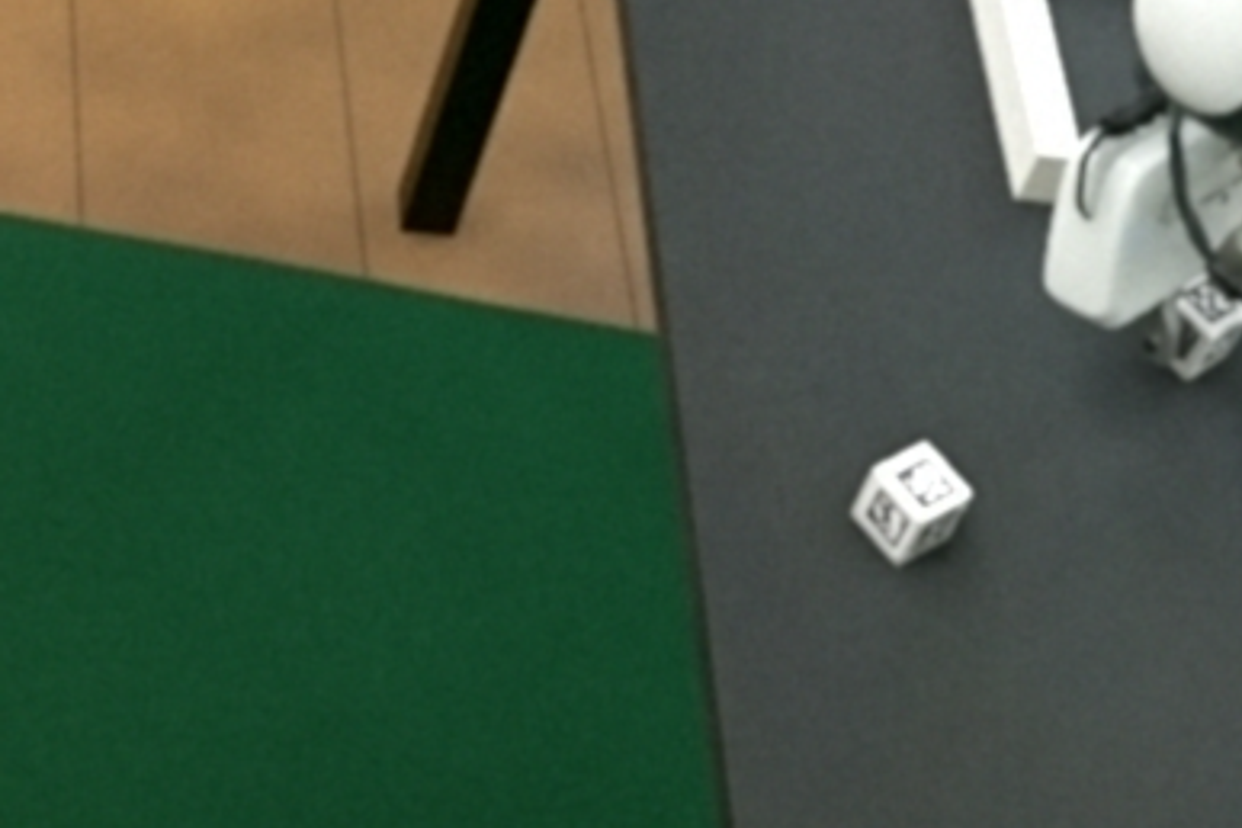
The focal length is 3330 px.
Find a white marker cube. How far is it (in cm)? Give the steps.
Position in the image: (925, 492)
Endpoints: (873, 535), (949, 469)
Size in the image = √((949 − 873)² + (535 − 469)²) = 101 px
Real size ≈ 4.0 cm
Distance from the camera = focal length × real size ÷ size in the image = 3330 × 4.0 ÷ 101 = 131.9 cm
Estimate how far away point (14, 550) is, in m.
2.04
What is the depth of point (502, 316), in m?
2.32
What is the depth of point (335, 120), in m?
2.38
